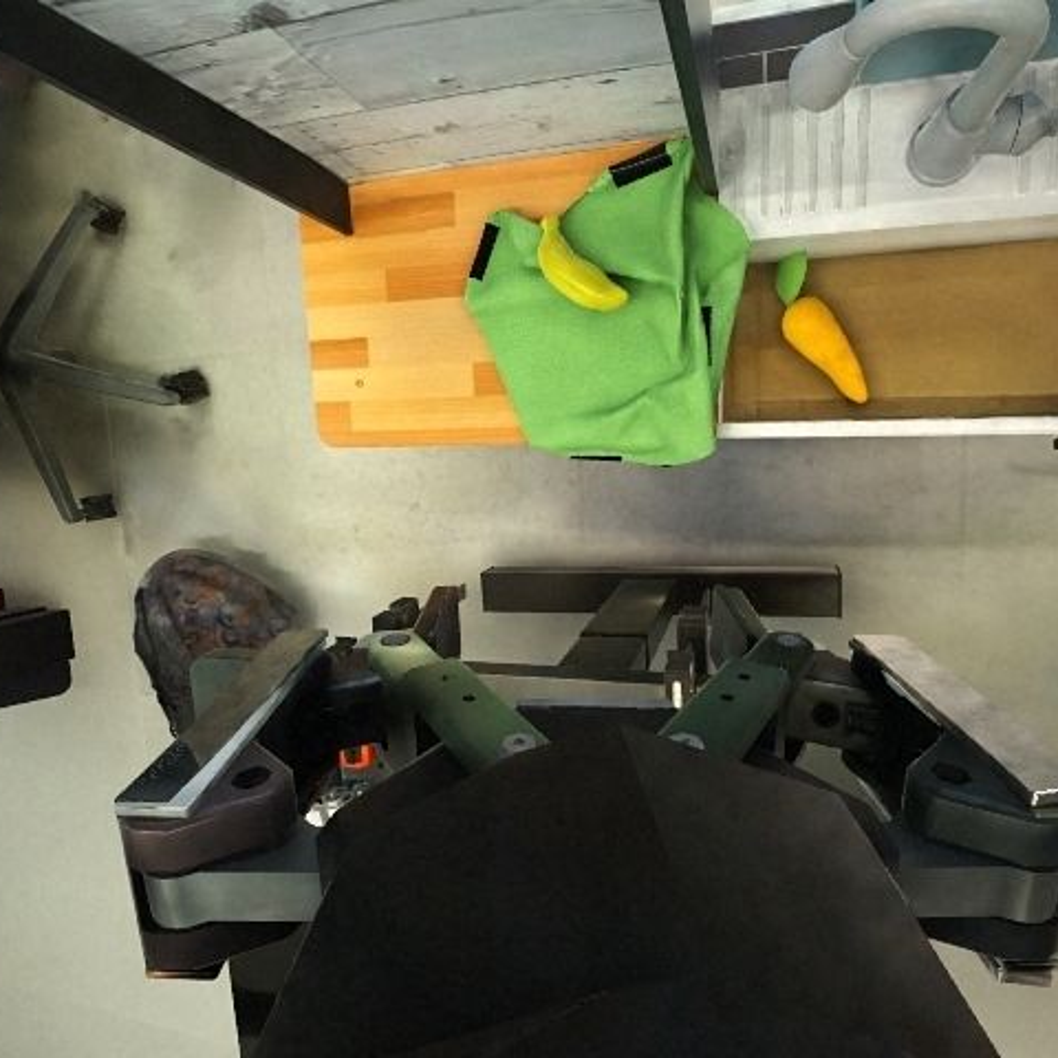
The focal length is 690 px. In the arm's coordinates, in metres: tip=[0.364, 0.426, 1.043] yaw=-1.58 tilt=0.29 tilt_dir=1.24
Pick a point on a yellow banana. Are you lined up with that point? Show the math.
Yellow banana: pixel (602, 292)
Going straight down, the gripper lands at: (730, 445)
Error right in the picture ≈ -0.081 m
Error up in the picture ≈ 0.153 m
Picture right, in the arm's axes = (cos(yaw), sin(yaw)) = (cos(-1.58), sin(-1.58)) = (-0.009, -1.000)
Picture up, in the arm's axes = (-sin(yaw), cos(yaw)) = (1.000, -0.009)
Move = error right · picture right + error up · picture up = -0.081 · (-0.009, -1.000) + 0.153 · (1.000, -0.009) = (0.154, 0.080) m
Goal = tip + move = (0.364, 0.426) + (0.154, 0.080) = (0.518, 0.506) m
Distance to move = √(0.154² + 0.080²) = 0.174 m
Lined up (within 0.02 m)? 0.174 ≥ 0.02, so no
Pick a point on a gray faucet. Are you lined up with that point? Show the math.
Gray faucet: pixel (818, 73)
Going straight down, the gripper lands at: (730, 445)
Error right in the picture ≈ 0.070 m
Error up in the picture ≈ 0.248 m
Picture right, in the arm's axes = (cos(yaw), sin(yaw)) = (cos(-1.58), sin(-1.58)) = (-0.009, -1.000)
Picture up, in the arm's axes = (-sin(yaw), cos(yaw)) = (1.000, -0.009)
Move = error right · picture right + error up · picture up = 0.070 · (-0.009, -1.000) + 0.248 · (1.000, -0.009) = (0.247, -0.072) m
Goal = tip + move = (0.364, 0.426) + (0.247, -0.072) = (0.611, 0.354) m
Distance to move = √(0.247² + (-0.072)²) = 0.257 m
Lined up (within 0.02 m)? 0.257 ≥ 0.02, so no
